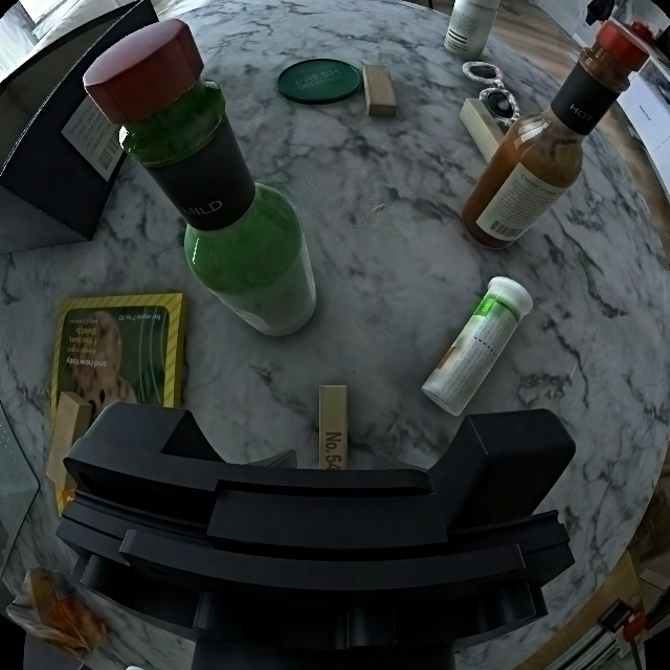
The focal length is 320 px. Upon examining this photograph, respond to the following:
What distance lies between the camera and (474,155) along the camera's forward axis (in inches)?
9.08

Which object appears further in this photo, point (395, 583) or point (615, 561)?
point (615, 561)

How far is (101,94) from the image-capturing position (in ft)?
0.111

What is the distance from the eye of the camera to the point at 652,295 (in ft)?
0.679

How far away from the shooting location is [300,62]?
0.250m

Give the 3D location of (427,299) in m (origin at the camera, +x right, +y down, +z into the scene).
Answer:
(0.062, -0.024, 0.206)

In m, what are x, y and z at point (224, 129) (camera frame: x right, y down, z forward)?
(-0.026, -0.048, 0.060)

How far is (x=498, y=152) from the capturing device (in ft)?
0.483

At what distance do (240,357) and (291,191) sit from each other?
0.424 feet

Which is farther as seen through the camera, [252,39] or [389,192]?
[252,39]

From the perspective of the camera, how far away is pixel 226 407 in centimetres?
19.4

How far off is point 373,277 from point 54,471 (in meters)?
0.282

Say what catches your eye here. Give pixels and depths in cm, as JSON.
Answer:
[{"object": "white tube", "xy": [462, 354], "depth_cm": 17.2}, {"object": "green bottle", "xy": [263, 227], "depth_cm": 10.1}, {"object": "brown sauce bottle", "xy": [513, 200], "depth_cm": 15.5}]

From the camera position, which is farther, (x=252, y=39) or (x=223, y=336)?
(x=252, y=39)

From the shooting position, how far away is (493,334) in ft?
0.560

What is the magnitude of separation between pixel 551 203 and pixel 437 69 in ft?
0.812

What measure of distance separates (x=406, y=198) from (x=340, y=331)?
114mm

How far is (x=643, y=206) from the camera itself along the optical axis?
22.7 centimetres
